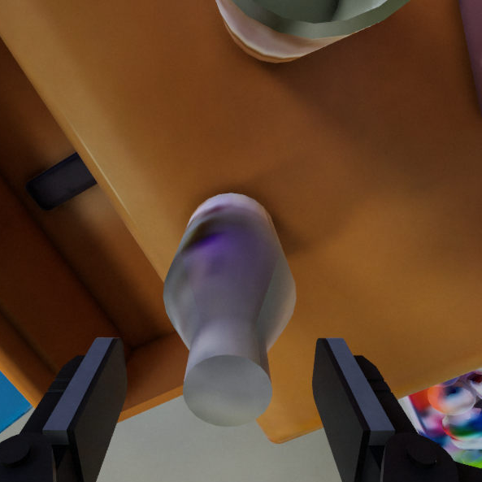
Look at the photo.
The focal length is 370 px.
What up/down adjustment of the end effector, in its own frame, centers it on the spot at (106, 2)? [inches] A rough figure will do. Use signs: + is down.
-5
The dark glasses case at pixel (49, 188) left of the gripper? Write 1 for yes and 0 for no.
1
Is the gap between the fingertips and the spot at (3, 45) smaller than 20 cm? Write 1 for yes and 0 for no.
0
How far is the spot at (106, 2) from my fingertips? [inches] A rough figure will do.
8
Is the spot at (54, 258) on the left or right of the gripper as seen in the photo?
left
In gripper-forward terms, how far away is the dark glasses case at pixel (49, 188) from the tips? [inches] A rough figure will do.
12
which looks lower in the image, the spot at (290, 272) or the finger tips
the finger tips
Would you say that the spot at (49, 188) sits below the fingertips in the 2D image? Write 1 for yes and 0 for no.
0
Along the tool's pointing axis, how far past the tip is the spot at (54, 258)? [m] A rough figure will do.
0.32
